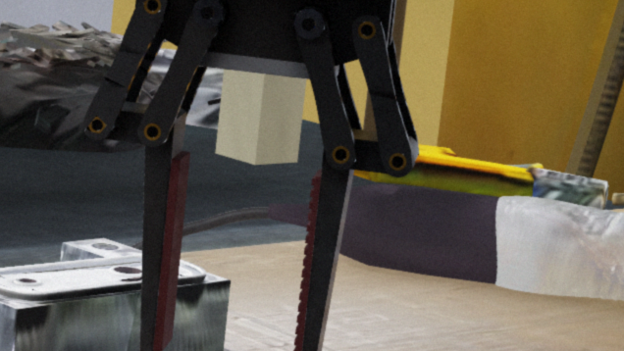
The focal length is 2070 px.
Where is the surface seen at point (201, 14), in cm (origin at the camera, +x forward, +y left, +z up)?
(69.9, 3.7, 5.5)

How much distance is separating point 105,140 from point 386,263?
35.2 centimetres

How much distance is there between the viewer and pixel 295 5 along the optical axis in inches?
27.67

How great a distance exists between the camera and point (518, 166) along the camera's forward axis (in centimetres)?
142.2

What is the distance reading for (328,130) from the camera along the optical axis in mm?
704

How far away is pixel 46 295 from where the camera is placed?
30.10 inches

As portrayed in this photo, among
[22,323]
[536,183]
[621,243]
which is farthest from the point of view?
[536,183]

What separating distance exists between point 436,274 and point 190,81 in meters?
0.379

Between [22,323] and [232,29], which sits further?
[22,323]

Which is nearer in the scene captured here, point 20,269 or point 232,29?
point 232,29

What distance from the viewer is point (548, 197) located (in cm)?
133.9

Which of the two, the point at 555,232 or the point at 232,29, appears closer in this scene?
the point at 232,29

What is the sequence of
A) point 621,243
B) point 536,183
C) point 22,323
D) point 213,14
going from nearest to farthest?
point 213,14 < point 22,323 < point 621,243 < point 536,183

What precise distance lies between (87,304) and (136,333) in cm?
3.1

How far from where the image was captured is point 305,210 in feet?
3.532

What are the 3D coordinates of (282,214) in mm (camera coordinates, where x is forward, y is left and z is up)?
(1079, 16, -20)

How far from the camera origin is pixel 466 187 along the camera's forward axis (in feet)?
4.449

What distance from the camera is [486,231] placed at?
1.048 meters

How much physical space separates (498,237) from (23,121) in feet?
1.351

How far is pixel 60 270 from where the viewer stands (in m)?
0.814

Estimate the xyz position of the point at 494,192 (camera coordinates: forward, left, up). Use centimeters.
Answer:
(134.9, -11.9, -1.1)

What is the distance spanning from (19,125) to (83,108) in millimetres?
43
